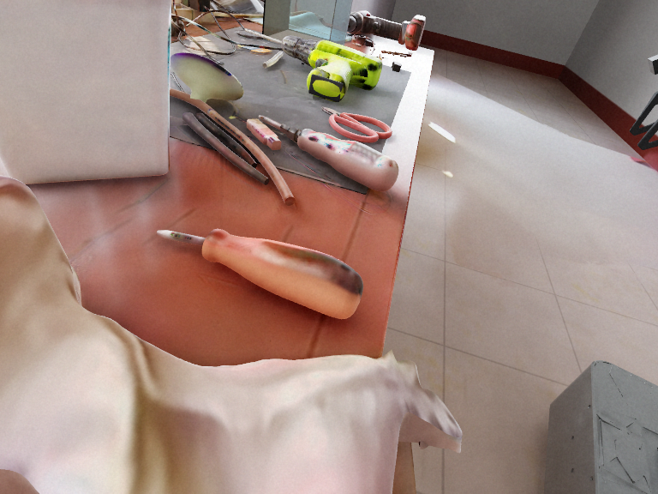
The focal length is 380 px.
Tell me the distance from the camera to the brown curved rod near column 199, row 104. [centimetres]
44.1
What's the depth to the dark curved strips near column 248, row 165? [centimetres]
35.4
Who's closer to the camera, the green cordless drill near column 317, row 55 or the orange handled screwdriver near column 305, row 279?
orange handled screwdriver
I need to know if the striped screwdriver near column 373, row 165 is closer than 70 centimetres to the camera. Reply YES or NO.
YES.
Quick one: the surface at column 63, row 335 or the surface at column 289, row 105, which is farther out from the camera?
surface at column 289, row 105
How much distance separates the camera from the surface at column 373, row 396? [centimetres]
19.2
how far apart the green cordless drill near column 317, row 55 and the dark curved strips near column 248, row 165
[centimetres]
37.7
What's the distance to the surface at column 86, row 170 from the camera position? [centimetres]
29.4
